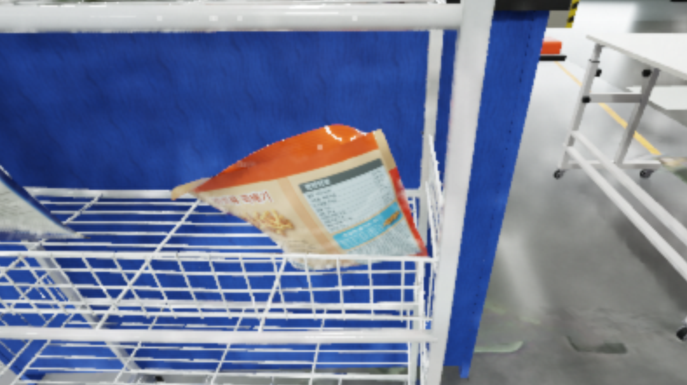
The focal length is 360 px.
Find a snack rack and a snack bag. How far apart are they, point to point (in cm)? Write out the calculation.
Snack rack: at (471, 54), depth ~ 19.3 cm
Snack bag: at (299, 176), depth ~ 25.0 cm
Gap in the image plane ~ 12.2 cm
Depth gap = 25.0 - 19.3 = 5.7 cm
Total distance = sqrt(gap in the image plane**2 + depth gap**2) = sqrt(12.2**2 + 5.7**2) = 13.5 cm
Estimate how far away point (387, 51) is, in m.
0.488
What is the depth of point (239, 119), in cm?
54.1
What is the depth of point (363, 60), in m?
0.494
